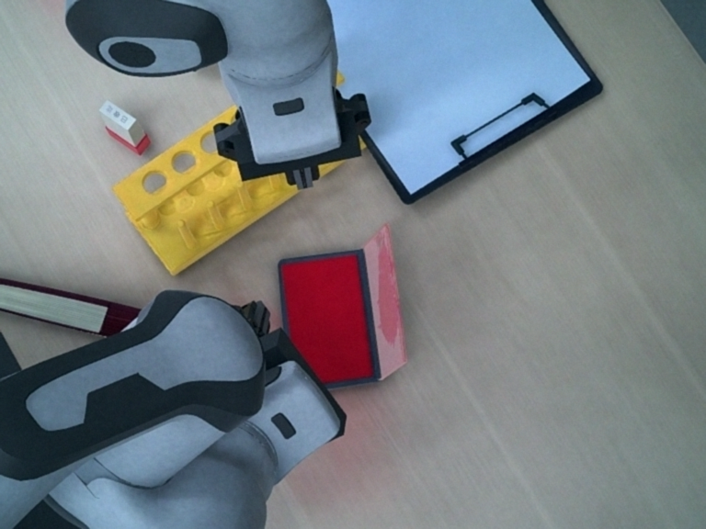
(1) Where along the depth axis is the yellow test tube rack at (184, 230), counting from the camera? I need it in meters. Format: JSON
Solution: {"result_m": 1.46}
(2) how far away is the point at (43, 490) from the camera in this shot
I need it in meters. Format: JSON
Solution: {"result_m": 0.93}
(3) I'm checking: the point at (616, 221) further than 0.85 metres from the camera? Format: JSON
Solution: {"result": true}
